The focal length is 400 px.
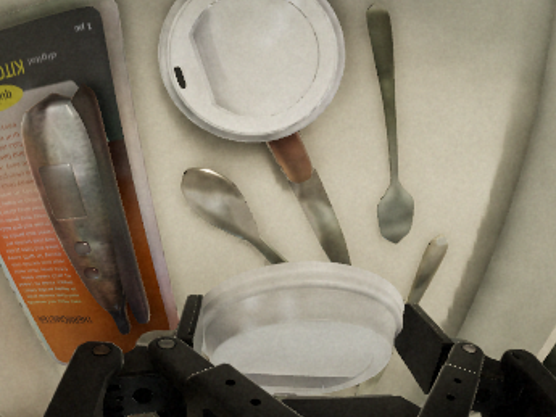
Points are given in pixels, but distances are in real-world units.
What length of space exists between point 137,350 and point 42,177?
0.132 meters

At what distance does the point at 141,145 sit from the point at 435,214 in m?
0.193

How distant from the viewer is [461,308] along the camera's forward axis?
0.314 m

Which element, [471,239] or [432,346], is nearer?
[432,346]

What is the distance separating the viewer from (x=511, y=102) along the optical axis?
220mm

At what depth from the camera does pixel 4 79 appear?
17.4 centimetres

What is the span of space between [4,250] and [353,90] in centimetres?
24.8

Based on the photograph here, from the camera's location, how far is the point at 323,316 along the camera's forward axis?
5.12 inches

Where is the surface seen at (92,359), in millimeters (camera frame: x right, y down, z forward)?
(-49, 40, 93)

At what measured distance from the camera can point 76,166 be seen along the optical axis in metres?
0.191

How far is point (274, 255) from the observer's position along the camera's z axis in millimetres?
257

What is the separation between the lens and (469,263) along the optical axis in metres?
0.287

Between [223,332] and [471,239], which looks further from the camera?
[471,239]

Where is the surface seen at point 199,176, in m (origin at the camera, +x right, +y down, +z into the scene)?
(-0.044, -0.019, 0.222)

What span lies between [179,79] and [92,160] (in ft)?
0.205

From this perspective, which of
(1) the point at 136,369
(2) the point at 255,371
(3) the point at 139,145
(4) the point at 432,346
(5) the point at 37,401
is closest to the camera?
(1) the point at 136,369

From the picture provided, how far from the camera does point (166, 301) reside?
0.270 metres
